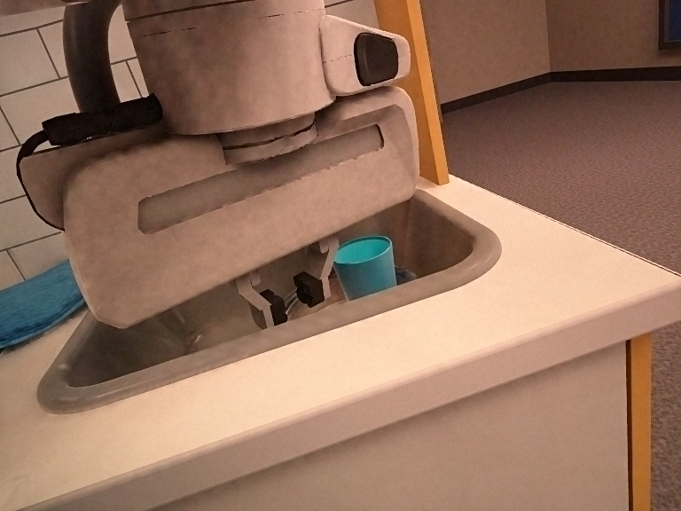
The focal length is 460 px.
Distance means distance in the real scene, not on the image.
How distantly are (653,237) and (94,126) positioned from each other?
1.67m

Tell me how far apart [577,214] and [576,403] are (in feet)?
5.76

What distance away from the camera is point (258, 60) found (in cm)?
18.2

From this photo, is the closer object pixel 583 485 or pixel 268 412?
pixel 268 412

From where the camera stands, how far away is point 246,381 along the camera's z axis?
0.618ft

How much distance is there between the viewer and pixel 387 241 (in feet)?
1.02

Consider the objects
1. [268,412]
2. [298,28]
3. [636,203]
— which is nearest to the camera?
[268,412]

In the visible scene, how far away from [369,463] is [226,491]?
57mm

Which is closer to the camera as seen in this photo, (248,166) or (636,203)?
(248,166)

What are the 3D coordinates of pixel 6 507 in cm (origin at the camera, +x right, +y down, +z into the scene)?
(-11.4, 8.6, 15.7)

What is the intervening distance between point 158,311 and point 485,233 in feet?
0.56

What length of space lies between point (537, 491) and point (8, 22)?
45.0 cm

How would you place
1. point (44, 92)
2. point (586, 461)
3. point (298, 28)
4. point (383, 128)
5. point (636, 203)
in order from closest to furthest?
point (298, 28)
point (586, 461)
point (383, 128)
point (44, 92)
point (636, 203)

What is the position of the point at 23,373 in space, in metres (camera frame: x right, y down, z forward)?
(-0.171, 0.063, 0.248)

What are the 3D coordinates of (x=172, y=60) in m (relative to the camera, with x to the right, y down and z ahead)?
(-0.067, -0.077, 0.183)

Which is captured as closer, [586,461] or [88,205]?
[88,205]

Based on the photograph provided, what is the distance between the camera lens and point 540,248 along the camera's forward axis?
0.745 ft

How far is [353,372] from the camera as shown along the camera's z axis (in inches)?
6.94

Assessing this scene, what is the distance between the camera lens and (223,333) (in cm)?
36.9

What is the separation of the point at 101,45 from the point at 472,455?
267 millimetres

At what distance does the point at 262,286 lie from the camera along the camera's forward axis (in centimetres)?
37.7

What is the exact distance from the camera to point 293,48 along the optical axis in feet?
0.62

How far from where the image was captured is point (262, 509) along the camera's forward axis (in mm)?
185
